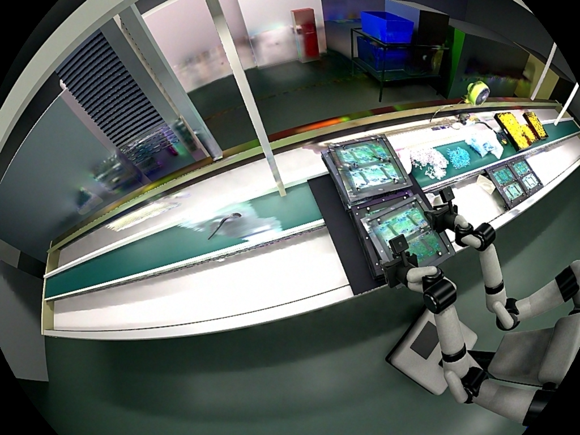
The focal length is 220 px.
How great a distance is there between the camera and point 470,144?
890 mm

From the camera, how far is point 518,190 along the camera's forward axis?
0.734 m

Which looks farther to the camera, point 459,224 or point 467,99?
point 467,99

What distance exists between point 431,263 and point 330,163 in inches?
20.56

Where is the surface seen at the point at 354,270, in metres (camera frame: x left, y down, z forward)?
(-0.229, 0.187, 0.734)

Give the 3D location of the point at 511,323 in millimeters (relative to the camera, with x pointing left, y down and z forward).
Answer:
(-629, 302, 337)

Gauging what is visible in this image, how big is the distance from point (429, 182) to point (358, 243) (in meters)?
0.465

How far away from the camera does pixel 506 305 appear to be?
1.253 feet

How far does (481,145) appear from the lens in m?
0.849

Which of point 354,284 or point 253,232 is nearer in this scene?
point 354,284

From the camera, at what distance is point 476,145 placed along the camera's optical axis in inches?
34.09

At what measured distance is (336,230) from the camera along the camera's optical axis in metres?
0.816

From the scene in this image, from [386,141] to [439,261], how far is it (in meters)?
0.516

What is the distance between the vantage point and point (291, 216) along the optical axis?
0.892 meters

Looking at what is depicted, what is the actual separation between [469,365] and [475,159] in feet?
3.402

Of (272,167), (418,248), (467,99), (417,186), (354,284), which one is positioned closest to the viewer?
(418,248)

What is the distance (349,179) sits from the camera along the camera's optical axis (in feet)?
2.541
